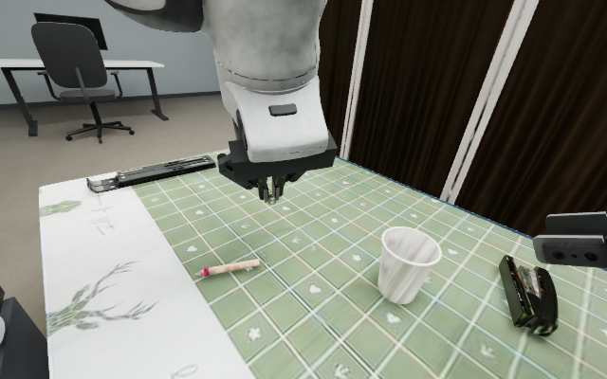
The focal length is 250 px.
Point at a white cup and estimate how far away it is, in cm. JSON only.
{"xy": [401, 281], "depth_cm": 32.3}
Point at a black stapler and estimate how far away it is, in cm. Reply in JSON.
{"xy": [521, 293], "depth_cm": 33.8}
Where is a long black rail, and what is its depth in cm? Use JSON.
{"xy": [121, 175], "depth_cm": 59.4}
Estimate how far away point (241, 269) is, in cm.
38.7
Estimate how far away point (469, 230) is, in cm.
50.4
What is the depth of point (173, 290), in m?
0.35
